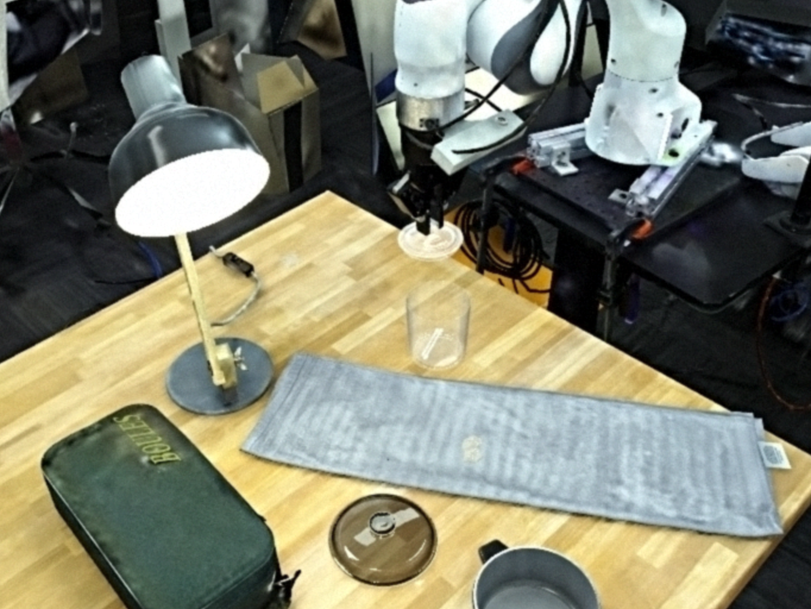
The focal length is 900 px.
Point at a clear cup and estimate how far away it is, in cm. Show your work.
Position in the image: (444, 340)
Edges: (438, 281), (438, 371)
Apparent span = 371 - 281 = 90 px
Actual span ≈ 12.4 cm
Distance = focal length · actual span / apparent span = 900 · 12.4 / 90 = 124.0 cm
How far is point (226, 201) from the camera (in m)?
0.949
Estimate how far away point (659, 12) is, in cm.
135.4
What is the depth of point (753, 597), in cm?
175.7
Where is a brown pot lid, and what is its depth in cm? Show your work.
Position in the image: (407, 541)
Edges: (328, 540), (438, 540)
Apparent span = 438 - 328 = 110 px
Actual span ≈ 12.5 cm
Distance = focal length · actual span / apparent span = 900 · 12.5 / 110 = 102.3 cm
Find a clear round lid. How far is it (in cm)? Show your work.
Position in the image: (450, 244)
Edges: (399, 247), (461, 233)
Apparent span = √((461 - 399)² + (247 - 233)²) = 64 px
Actual span ≈ 9.3 cm
Distance = focal length · actual span / apparent span = 900 · 9.3 / 64 = 130.8 cm
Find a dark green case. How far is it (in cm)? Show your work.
Position in the image: (183, 522)
Edges: (104, 577), (232, 486)
Apparent span = √((232 - 104)² + (577 - 486)²) = 157 px
Actual span ≈ 16.4 cm
Distance = focal length · actual span / apparent span = 900 · 16.4 / 157 = 94.0 cm
